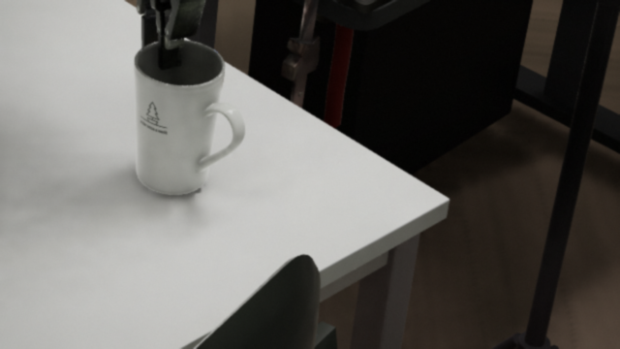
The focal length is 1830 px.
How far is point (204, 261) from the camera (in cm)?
166.7
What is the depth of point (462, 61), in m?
3.034
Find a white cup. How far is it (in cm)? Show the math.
Location: (174, 111)
Edges: (188, 40), (191, 191)
Size in pixels = √((191 − 188)² + (191 − 40)²) = 151 px
Actual size ≈ 14.3 cm
Depth = focal length × actual size ÷ size in pixels = 1830 × 14.3 ÷ 151 = 173.3 cm
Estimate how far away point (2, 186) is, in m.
1.730
